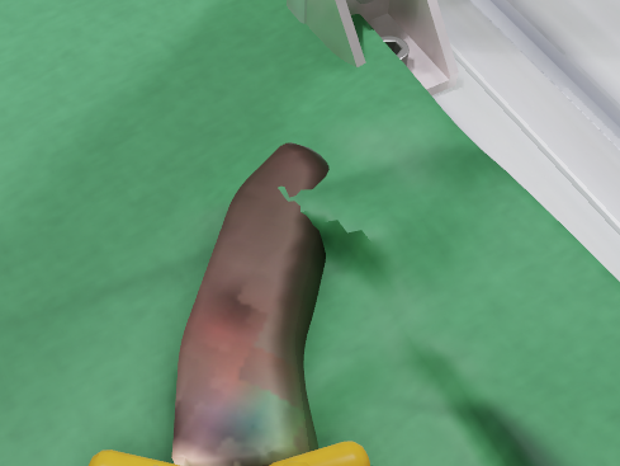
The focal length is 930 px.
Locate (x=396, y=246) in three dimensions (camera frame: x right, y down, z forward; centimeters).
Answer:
(1.9, 0.3, 20.4)

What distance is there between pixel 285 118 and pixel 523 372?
89mm

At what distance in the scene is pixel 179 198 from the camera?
224 millimetres

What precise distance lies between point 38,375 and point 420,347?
0.081 meters

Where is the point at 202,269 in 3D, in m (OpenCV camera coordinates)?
(-0.025, 0.008, 0.212)

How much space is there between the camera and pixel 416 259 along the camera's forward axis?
0.673 ft

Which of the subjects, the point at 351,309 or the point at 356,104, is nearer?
the point at 351,309

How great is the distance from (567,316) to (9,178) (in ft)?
0.443

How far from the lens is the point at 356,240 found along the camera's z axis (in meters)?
0.206

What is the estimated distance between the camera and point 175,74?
24.9 cm

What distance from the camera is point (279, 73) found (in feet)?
0.819

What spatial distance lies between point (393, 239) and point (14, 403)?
0.088 meters

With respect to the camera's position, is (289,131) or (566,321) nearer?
(566,321)

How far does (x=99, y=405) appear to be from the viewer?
0.627 ft

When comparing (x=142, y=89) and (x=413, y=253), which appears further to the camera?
(x=142, y=89)

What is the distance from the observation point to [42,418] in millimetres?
189

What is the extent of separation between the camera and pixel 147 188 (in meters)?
0.226

